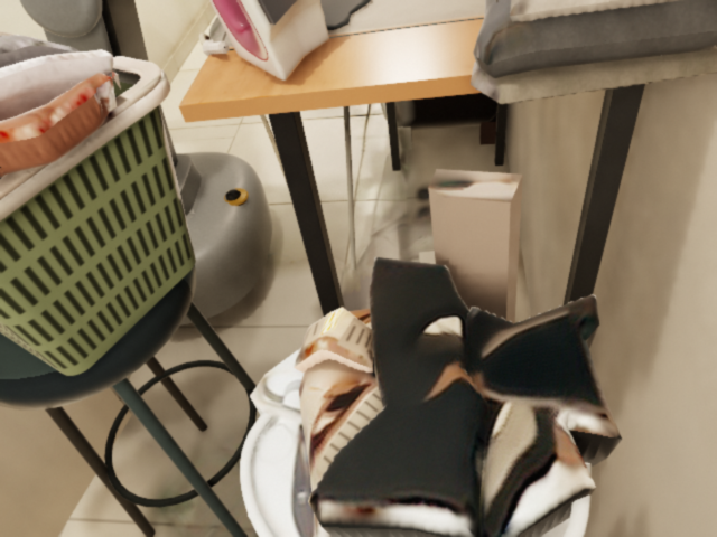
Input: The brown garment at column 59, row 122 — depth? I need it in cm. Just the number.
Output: 46.0
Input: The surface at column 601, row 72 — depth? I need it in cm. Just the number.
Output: 43.0
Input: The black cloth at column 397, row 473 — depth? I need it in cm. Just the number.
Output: 39.6
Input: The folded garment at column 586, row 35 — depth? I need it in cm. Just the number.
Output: 40.9
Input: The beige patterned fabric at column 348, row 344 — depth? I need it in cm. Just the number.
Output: 48.3
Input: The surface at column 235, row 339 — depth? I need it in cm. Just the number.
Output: 152.1
